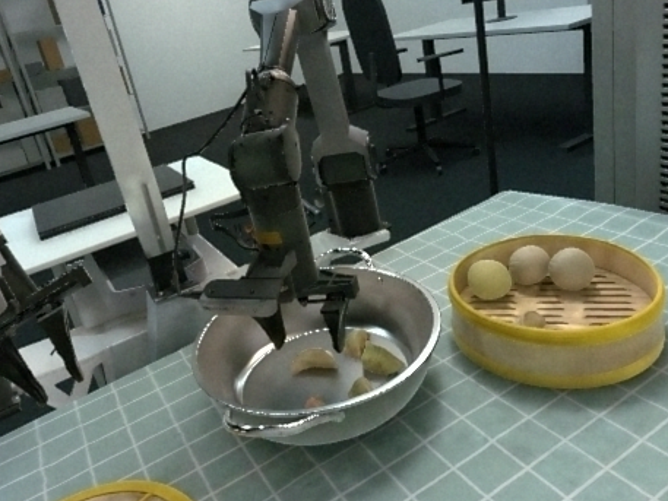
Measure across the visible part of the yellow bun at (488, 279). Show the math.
True size ≈ 5.0 cm
Edges: (468, 279), (511, 279)
Size in the image = 511 - 468 = 43 px
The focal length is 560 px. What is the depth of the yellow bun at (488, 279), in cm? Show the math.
Distance = focal length × true size / size in the image = 560 × 5.0 / 43 = 65.1 cm
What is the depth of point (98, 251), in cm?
113.3
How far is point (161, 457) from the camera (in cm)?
58.4
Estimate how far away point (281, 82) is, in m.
0.59
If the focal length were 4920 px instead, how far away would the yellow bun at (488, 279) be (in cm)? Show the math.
Distance = focal length × true size / size in the image = 4920 × 5.0 / 43 = 572.1 cm
